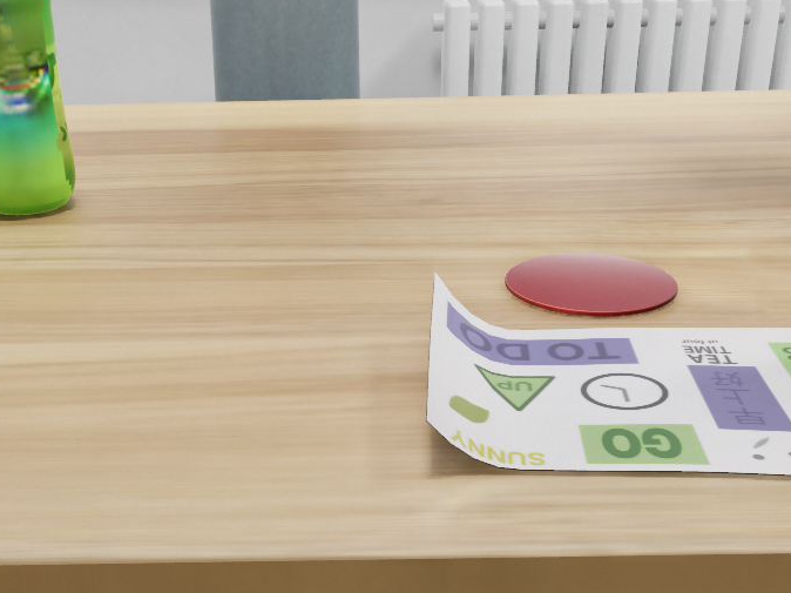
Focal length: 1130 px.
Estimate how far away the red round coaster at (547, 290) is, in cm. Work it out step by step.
Real span ≈ 8.8 cm
Edges: (506, 284), (678, 284)
Apparent span = 678 − 506 = 172 px
Depth = focal length × real span ÷ apparent span = 1130 × 8.8 ÷ 172 = 57.8 cm
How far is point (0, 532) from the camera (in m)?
0.39
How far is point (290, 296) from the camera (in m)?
0.59
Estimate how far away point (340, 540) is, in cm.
38.2
